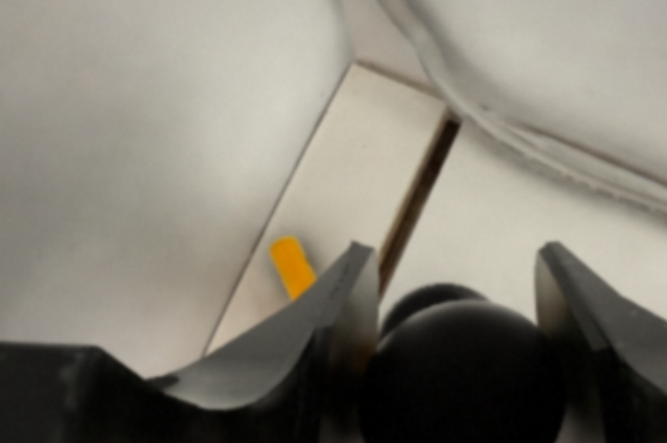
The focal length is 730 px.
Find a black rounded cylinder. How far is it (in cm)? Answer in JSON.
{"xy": [453, 405], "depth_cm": 9.6}
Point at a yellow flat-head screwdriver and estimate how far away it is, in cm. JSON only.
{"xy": [291, 250], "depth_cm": 28.5}
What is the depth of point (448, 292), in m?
0.210
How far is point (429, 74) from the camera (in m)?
0.276
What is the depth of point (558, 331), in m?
0.117
